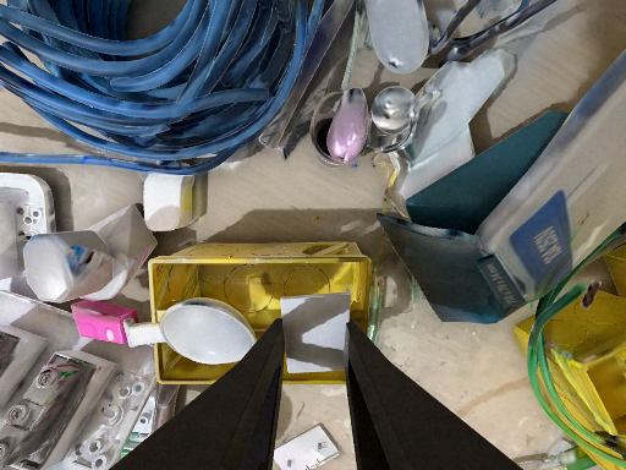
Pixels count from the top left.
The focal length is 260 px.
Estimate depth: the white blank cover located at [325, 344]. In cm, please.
10.4 centimetres or so.
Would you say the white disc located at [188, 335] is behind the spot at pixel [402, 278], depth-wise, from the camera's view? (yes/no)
No
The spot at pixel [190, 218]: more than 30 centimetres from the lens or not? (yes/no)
No
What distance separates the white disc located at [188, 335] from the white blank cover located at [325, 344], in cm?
About 5.7 centimetres.
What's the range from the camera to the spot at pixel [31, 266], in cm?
It's 11.2 centimetres away.
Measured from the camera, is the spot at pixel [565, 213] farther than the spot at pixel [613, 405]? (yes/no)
No
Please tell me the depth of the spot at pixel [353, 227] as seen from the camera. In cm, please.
16.5 centimetres or so.
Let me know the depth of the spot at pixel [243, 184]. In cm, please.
Estimated at 16.1 centimetres.
